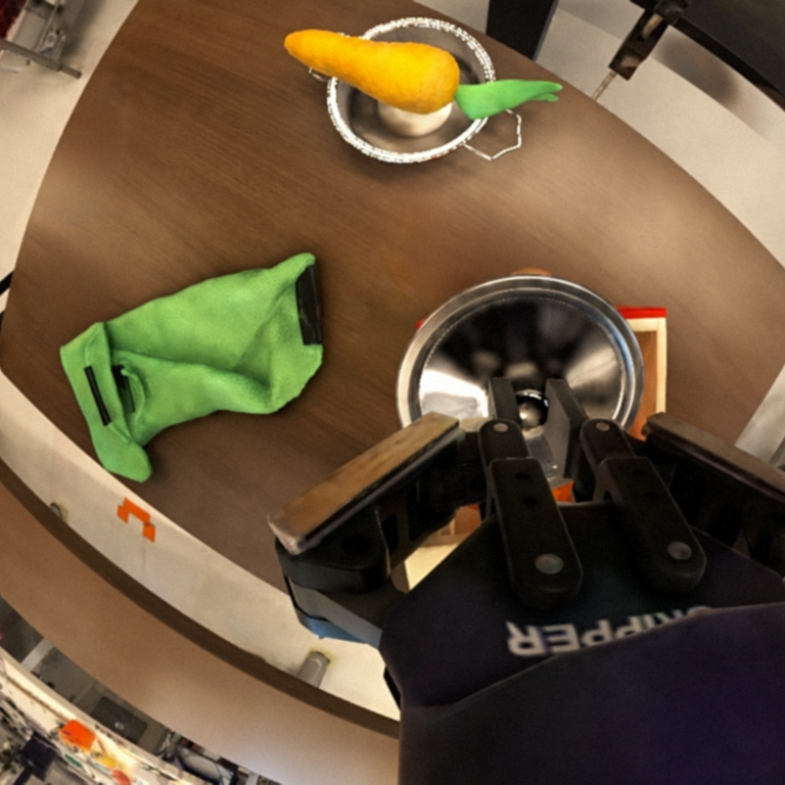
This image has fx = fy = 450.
required vertical end effector shift to the plush carrot at [415, 64], wrist frame: Up: 0.15m.
the green cloth at [165, 379] side relative to gripper (left/right): Left.
forward reach from the jaw tips to the plush carrot at [415, 64]: 0.09m.
camera range to the green cloth at [165, 379]: 0.27m.
